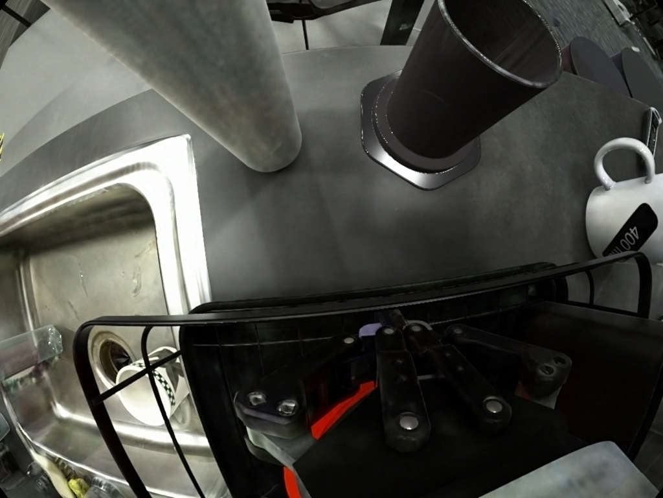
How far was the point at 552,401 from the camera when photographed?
67 millimetres

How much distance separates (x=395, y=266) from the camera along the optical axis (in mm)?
208

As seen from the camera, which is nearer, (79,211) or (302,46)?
(79,211)

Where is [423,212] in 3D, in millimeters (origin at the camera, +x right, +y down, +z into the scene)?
(71, -28, 208)

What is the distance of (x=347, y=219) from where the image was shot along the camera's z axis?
20.7 centimetres

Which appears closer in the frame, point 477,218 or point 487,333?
point 487,333

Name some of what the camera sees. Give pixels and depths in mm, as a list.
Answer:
- clear bottle (32,351): 244 mm
- black drying rack (397,302): 82 mm
- dark grey hollow cylinder (491,54): 120 mm

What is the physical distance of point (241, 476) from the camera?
17.9cm

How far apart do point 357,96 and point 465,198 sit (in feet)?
0.394

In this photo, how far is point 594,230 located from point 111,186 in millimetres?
473

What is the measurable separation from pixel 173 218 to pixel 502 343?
0.232 metres

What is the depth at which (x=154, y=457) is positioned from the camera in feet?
0.937

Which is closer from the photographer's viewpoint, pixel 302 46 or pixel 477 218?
pixel 477 218

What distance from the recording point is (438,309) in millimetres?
189

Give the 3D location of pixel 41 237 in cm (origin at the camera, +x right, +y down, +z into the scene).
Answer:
(-50.4, -2.0, 30.3)

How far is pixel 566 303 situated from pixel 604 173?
0.163 m

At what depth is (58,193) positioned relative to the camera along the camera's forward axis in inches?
7.67

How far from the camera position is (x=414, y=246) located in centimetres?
20.8
